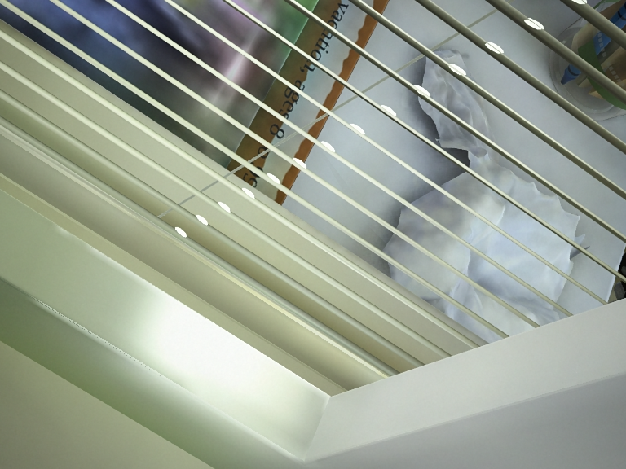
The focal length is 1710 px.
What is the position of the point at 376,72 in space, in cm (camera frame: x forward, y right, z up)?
(87.5, 3.2, 8.3)

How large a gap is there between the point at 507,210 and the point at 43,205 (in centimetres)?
27.2

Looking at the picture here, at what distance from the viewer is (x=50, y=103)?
27.30 inches

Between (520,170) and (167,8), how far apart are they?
0.240 m

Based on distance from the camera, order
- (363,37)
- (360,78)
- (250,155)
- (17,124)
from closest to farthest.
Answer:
1. (17,124)
2. (250,155)
3. (363,37)
4. (360,78)

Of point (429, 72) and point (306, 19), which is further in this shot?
point (429, 72)

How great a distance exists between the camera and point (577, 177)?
92.6cm

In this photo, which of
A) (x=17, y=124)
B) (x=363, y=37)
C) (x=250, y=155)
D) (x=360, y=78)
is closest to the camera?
(x=17, y=124)

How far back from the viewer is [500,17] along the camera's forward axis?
0.927 m

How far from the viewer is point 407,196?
34.05 inches

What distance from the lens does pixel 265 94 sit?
771 mm

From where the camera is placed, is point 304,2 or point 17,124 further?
point 304,2

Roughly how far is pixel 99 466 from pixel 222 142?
0.539 feet

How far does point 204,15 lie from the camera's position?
76.5cm

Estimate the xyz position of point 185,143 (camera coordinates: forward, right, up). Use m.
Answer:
(0.722, -0.054, 0.038)

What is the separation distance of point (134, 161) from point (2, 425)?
126mm

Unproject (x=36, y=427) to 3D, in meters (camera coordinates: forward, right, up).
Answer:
(0.654, -0.106, -0.074)

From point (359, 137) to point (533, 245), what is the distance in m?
0.105

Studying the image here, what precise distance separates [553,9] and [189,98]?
0.280 metres

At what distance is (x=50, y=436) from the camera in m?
0.656

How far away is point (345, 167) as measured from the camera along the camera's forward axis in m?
0.850

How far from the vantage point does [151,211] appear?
70.4cm
